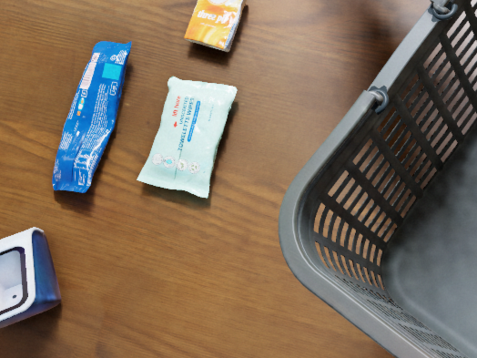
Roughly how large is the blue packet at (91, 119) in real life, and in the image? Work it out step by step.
Physical size ≈ 18.6 cm
Edge pixels: (66, 190), (119, 42)
Size in pixels = √((119 − 66)² + (190 − 42)²) = 157 px
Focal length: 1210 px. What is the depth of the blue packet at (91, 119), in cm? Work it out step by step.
Depth = focal length × physical size / size in pixels = 1210 × 18.6 / 157 = 143.4 cm
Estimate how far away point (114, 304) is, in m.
1.372
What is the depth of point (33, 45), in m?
1.499
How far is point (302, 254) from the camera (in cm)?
103.3
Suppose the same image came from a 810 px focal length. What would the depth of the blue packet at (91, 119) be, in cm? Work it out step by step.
Depth = focal length × physical size / size in pixels = 810 × 18.6 / 157 = 96.0 cm
